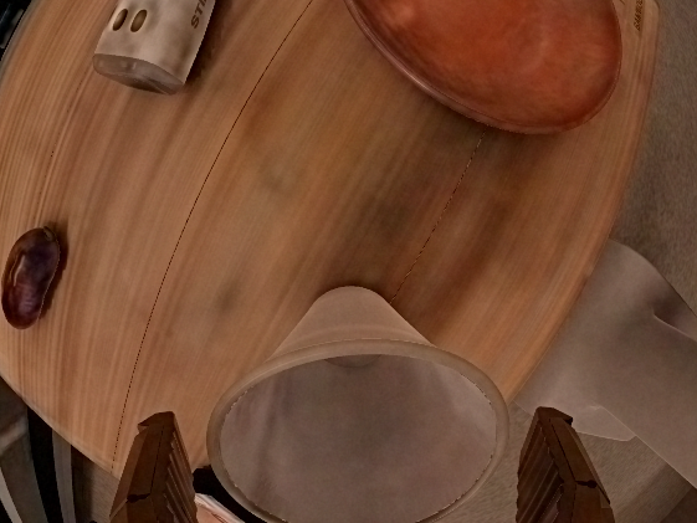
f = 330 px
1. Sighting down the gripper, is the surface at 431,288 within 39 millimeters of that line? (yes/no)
no
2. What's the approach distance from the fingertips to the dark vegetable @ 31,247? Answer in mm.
approx. 79 millimeters
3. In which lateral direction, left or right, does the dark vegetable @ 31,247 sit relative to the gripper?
left
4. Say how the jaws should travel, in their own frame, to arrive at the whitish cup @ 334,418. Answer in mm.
left by 10 millimeters, down by 37 millimeters, forward by 56 millimeters
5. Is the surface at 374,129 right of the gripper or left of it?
right
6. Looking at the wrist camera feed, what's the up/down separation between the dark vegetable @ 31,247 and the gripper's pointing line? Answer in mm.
up by 53 millimeters
